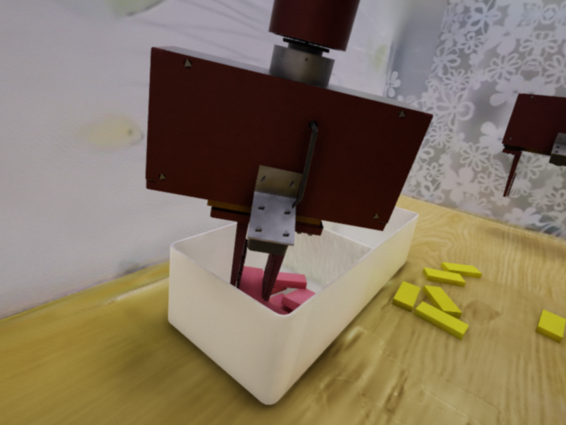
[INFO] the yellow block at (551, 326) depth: 32.3 cm
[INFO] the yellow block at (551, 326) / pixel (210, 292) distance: 34.4 cm
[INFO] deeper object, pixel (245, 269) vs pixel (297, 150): Pixel (245, 269)
